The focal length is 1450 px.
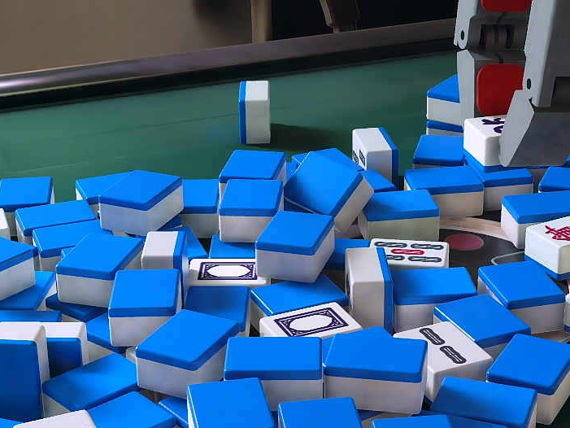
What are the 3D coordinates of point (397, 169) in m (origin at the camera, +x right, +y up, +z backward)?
(0.074, 0.029, -0.953)

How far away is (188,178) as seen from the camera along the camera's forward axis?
999 millimetres

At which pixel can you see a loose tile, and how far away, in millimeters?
(464, 182), 925 millimeters

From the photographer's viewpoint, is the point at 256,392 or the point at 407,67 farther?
the point at 407,67

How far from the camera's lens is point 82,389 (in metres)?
0.698

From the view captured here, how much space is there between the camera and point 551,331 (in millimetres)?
789

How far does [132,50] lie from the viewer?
2.222m

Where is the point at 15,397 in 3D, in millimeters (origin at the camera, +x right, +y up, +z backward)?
(-132, -89, -704)

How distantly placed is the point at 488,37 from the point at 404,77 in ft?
1.110

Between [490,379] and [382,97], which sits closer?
[490,379]

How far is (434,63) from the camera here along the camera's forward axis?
4.008 ft

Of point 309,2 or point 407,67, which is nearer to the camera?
point 407,67

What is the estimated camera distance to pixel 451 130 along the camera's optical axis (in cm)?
102.4

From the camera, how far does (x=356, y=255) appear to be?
0.802m

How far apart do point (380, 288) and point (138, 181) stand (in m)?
0.186

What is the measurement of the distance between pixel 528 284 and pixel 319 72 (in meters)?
0.455

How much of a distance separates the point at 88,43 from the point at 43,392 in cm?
152.8

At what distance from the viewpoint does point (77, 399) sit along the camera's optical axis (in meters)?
0.689
